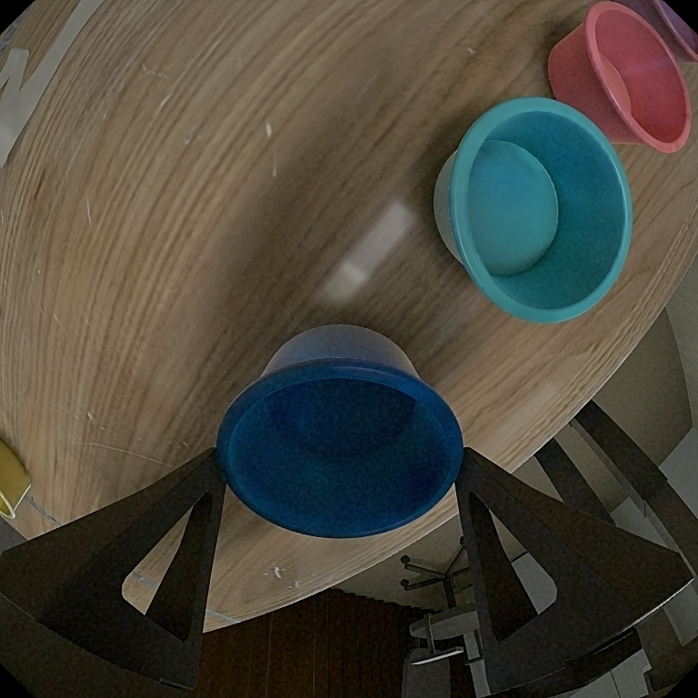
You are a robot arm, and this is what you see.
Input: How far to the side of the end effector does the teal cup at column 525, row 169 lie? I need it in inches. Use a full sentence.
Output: Measured sideways from the fingers, the position of the teal cup at column 525, row 169 is 3.1in to the right.
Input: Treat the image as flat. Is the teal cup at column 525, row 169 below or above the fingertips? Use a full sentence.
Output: In the image, the teal cup at column 525, row 169 is above the fingertips.
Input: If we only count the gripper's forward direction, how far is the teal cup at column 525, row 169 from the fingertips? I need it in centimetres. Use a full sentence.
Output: The axial distance from the jaws to the teal cup at column 525, row 169 is 5.3cm.
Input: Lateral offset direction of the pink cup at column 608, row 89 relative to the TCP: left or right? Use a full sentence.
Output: To bring the tool in line with the pink cup at column 608, row 89, nudge it right.
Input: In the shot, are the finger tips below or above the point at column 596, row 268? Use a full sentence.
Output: In the shot, the finger tips are below the point at column 596, row 268.
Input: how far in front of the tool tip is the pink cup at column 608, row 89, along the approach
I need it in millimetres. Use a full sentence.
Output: Looking down the gripper's axis, the fingertips are behind the pink cup at column 608, row 89 by 17mm.
